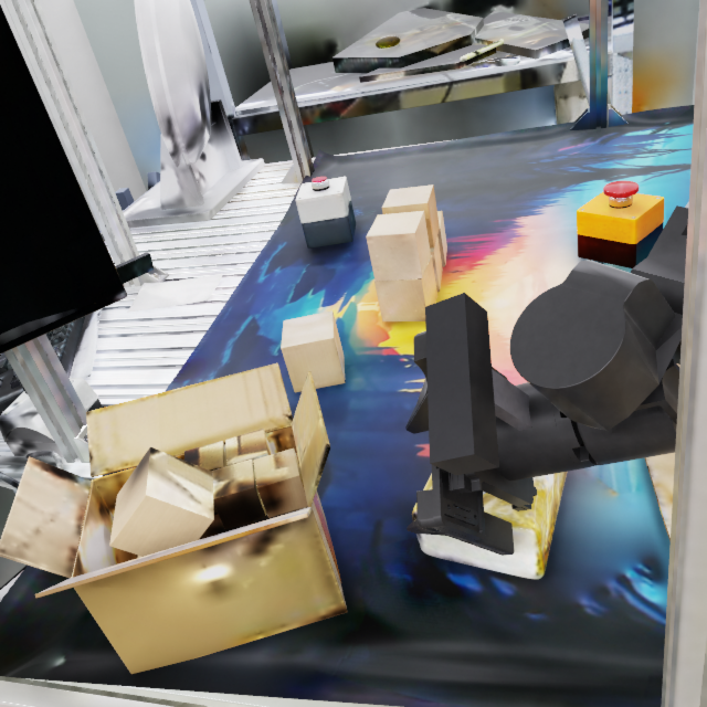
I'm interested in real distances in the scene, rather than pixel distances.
<question>Next, the distance between the spot at pixel x=476, y=602 and the spot at pixel x=180, y=44.</question>
<answer>1034 millimetres.</answer>
<question>Which of the spot at pixel x=67, y=177 and the wooden block @ x=316, y=349 is at the front, depth-wise?</question>
<answer>The spot at pixel x=67, y=177.</answer>
<question>What distance separates the white button box @ x=326, y=200 from the camera?</question>
<answer>1005 millimetres.</answer>
<question>Tell me how far into the scene the spot at pixel x=132, y=600 sits, measured from the camera.</question>
<answer>443 millimetres.</answer>
